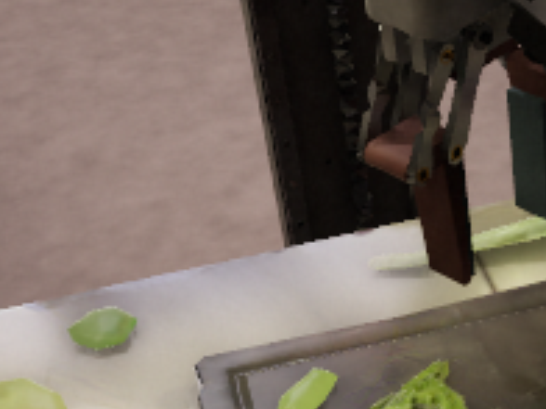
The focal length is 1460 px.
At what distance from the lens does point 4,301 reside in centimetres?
228.7

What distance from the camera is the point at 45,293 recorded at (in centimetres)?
228.9

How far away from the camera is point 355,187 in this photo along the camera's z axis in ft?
4.160

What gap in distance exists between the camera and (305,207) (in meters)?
1.256

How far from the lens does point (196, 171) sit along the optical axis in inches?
99.50

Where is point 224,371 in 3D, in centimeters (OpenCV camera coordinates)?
(-2.1, 7.3, 64.7)

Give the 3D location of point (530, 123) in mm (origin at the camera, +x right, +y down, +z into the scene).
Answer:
(105, -34, 597)

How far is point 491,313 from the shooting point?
655 mm

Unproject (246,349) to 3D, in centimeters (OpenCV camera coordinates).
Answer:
(-1.2, 6.5, 65.8)

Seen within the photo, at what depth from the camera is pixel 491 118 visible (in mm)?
2539

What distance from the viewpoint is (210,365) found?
65.2 cm

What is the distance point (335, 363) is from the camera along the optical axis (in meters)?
0.640
